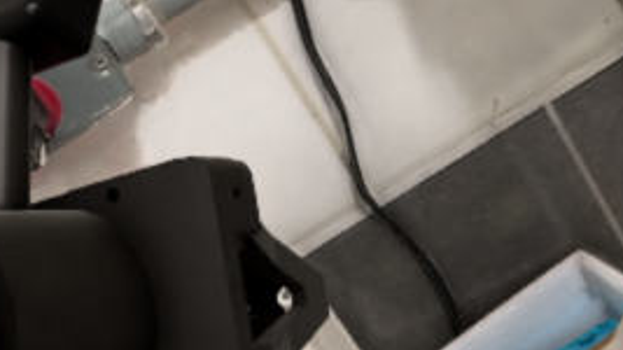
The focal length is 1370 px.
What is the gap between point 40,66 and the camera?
0.346m

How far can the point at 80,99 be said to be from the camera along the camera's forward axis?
597 mm

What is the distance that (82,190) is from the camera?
341 mm

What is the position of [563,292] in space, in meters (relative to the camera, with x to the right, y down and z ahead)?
(0.129, 0.061, 0.720)

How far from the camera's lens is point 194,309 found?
0.320 m

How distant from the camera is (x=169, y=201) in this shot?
1.066 feet

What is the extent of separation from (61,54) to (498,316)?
1.373ft

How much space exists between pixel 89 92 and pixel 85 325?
302 millimetres

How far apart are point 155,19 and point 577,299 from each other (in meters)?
0.272

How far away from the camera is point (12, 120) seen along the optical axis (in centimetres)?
33.2

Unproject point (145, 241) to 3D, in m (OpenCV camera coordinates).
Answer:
(-0.040, 0.016, 0.329)

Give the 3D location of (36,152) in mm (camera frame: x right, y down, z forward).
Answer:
(-113, -9, 556)

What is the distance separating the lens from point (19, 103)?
0.334 m

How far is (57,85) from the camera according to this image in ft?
1.944

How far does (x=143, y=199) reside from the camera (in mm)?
329

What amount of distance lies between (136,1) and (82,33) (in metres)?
0.267

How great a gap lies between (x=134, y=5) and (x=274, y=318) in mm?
226

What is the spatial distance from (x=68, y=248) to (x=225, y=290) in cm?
3.7
